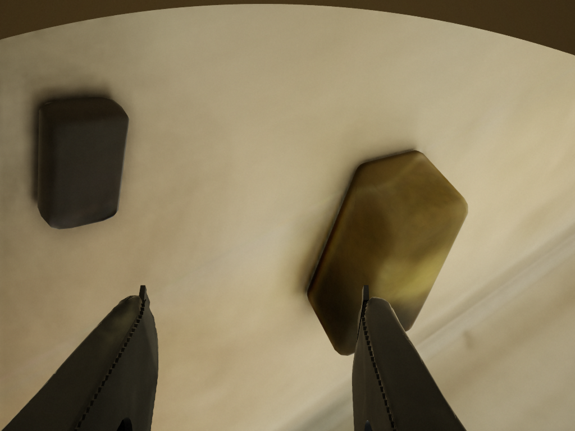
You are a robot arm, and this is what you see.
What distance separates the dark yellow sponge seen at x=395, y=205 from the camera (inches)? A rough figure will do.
Roughly 8 in.
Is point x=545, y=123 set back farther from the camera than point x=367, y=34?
Yep.
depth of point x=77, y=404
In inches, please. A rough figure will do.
Roughly 3 in.
